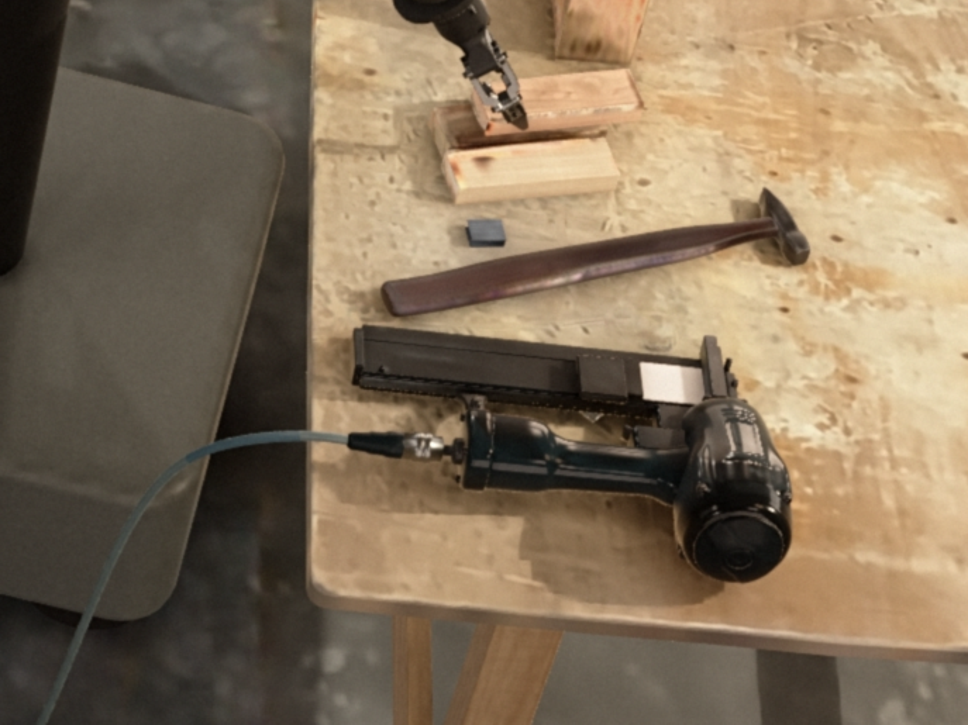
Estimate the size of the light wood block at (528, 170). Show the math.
True size ≈ 16.1 cm
Endpoints: (445, 177), (615, 164)
Apparent size = √((615 − 445)² + (177 − 164)²) = 170 px
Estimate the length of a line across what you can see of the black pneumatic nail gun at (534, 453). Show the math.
True size ≈ 36.9 cm
Endpoints: (346, 447), (783, 461)
Apparent size = √((783 − 346)² + (461 − 447)²) = 437 px
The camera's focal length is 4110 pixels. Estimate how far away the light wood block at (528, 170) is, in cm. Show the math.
Depth = focal length × true size / apparent size = 4110 × 16.1 / 170 = 389.2 cm
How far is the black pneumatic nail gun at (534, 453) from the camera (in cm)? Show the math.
Depth = focal length × true size / apparent size = 4110 × 36.9 / 437 = 347.0 cm
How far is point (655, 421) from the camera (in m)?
3.562
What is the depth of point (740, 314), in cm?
372.7
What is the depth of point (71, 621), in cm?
423.0
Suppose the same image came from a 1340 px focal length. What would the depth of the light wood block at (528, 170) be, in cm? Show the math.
Depth = focal length × true size / apparent size = 1340 × 16.1 / 170 = 126.9 cm
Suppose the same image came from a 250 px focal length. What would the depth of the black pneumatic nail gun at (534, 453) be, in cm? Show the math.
Depth = focal length × true size / apparent size = 250 × 36.9 / 437 = 21.1 cm
